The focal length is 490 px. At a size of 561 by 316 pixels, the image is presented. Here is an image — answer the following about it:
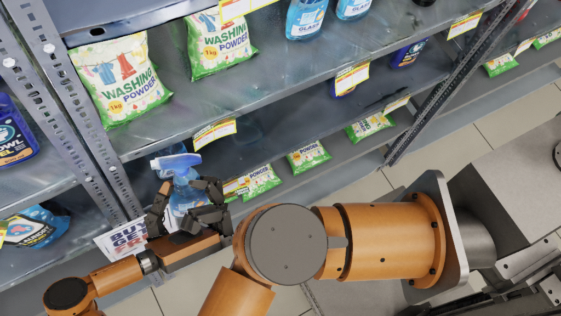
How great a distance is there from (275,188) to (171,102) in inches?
32.56

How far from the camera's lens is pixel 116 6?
0.648 meters

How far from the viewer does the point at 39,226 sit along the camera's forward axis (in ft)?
3.737

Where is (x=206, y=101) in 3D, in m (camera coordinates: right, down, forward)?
(-0.157, -0.119, 1.043)

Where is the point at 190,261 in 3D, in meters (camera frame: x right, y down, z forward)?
(-0.167, 0.193, 0.917)

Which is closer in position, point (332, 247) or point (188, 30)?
point (332, 247)

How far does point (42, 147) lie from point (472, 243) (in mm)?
821

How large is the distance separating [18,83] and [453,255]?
678 millimetres

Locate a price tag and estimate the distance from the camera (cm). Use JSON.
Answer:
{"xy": [224, 126], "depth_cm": 106.8}

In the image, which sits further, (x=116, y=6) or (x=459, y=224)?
(x=459, y=224)

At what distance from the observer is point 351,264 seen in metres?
0.780

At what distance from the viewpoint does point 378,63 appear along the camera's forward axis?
5.310 feet

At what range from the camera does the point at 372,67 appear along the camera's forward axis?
1609mm

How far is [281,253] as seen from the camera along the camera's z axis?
72.8 cm

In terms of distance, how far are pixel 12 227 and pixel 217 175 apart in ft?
1.718

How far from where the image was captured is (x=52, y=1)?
2.100ft

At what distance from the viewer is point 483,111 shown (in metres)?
2.522

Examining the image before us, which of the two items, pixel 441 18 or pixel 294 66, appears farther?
pixel 441 18
